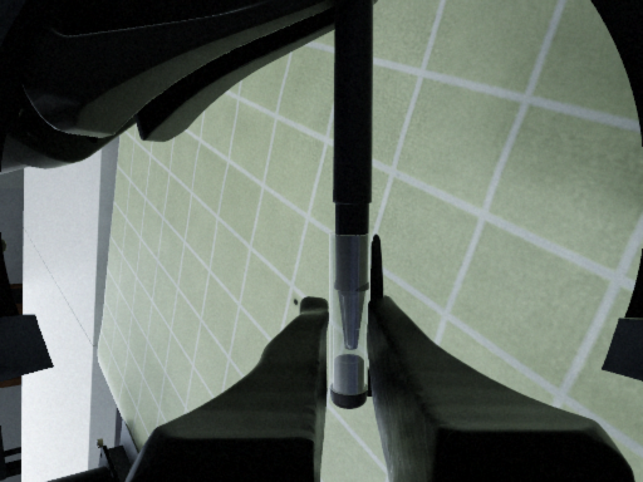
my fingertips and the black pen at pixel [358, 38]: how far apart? Approximately 0.069 meters.
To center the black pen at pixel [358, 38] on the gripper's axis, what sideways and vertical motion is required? Right by 0.001 meters and up by 0.069 meters.
